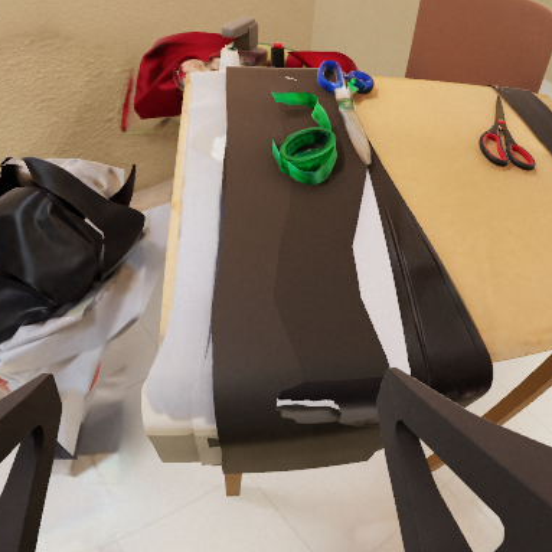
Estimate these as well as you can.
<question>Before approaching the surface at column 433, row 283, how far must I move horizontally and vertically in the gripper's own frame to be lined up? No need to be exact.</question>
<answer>right 7 in / down 4 in</answer>
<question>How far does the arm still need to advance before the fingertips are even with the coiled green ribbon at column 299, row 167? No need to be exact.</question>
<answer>13 in</answer>
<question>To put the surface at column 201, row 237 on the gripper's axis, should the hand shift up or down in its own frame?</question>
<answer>down</answer>
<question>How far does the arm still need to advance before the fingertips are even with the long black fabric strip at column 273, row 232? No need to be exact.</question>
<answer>11 in</answer>
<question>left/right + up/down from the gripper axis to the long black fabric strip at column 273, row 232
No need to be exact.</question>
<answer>right 2 in / down 3 in</answer>
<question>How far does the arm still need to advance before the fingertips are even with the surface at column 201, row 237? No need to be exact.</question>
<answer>11 in</answer>
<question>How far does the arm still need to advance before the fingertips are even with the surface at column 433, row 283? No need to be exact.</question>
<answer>8 in</answer>
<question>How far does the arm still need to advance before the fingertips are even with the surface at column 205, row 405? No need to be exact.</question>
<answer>5 in</answer>
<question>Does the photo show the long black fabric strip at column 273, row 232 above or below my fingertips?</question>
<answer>above</answer>
